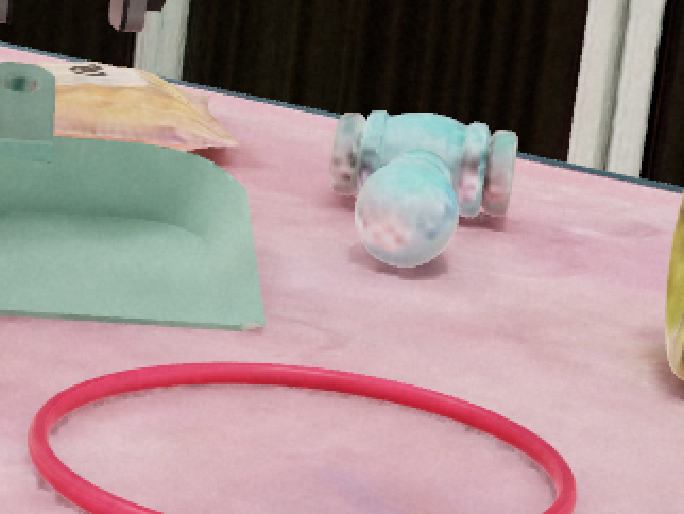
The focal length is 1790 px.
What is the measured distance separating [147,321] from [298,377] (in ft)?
0.195

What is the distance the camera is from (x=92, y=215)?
58.8 centimetres

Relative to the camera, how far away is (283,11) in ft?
5.207

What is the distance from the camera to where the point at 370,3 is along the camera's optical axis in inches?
58.87

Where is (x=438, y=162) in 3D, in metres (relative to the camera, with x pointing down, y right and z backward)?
(-0.033, 0.033, -0.618)

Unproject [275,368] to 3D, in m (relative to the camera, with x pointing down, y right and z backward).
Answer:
(0.027, -0.016, -0.432)

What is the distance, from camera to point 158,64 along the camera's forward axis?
1709 mm

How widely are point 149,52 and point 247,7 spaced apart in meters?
0.129

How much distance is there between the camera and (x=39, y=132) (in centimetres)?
58.7

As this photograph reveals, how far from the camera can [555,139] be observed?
1.341 metres

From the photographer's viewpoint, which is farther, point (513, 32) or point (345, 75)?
point (345, 75)

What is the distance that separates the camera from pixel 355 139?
0.649 metres

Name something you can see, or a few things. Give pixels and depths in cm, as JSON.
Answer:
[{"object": "green dustpan", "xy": [83, 249], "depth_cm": 54.1}, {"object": "turquoise toy hammer", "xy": [434, 151], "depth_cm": 64.3}]

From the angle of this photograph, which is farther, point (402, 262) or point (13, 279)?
point (402, 262)

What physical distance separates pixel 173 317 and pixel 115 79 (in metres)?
0.296

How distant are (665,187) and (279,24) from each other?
2.751ft

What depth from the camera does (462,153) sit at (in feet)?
2.115

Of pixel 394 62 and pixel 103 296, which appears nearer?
pixel 103 296
